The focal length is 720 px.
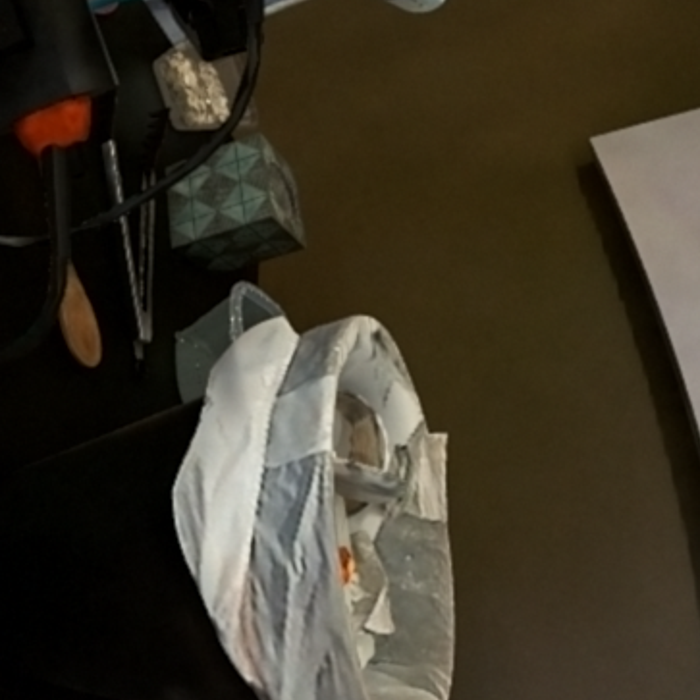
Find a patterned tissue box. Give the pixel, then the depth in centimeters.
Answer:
(234, 222), 79.2 centimeters

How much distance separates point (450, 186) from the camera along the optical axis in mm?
1053

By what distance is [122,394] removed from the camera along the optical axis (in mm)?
655

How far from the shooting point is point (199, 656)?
35.0 cm

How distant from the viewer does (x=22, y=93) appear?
7.12 inches

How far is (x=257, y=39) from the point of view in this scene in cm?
21.3

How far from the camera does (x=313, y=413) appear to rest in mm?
341

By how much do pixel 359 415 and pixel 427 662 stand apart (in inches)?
7.26

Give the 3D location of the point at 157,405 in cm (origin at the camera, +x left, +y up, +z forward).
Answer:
(19.4, -5.8, 71.0)

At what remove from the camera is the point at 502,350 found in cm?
86.1

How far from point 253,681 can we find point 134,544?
0.10 metres

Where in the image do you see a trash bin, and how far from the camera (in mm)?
(159, 560), 359 mm

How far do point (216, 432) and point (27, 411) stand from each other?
0.25m

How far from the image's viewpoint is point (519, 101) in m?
1.11

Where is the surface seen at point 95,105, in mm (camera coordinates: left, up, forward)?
(269, 265, 712)

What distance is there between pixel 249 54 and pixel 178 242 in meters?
0.62
